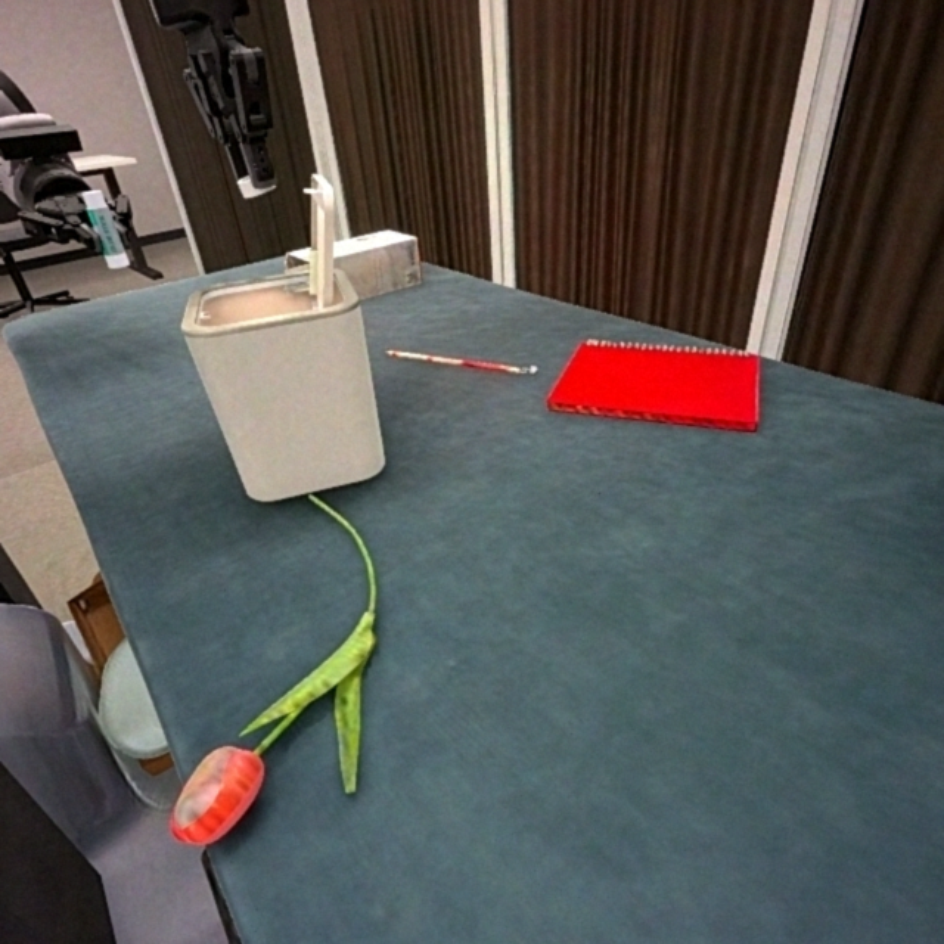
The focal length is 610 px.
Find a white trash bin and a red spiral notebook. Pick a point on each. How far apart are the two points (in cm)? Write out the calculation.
White trash bin: pixel (257, 370), depth: about 47.0 cm
Red spiral notebook: pixel (722, 378), depth: about 65.0 cm
Offset in the image plane: about 43.6 cm
Depth offset = 65.0 - 47.0 = 18.0 cm
Straight-line distance = sqrt(offset in the image plane^2 + depth offset^2) = sqrt(43.6^2 + 18.0^2) = 47.2 cm
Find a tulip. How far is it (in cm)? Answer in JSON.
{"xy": [226, 785], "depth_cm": 29.0}
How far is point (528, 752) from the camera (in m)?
0.323
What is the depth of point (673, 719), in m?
0.333
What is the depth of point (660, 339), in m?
0.779
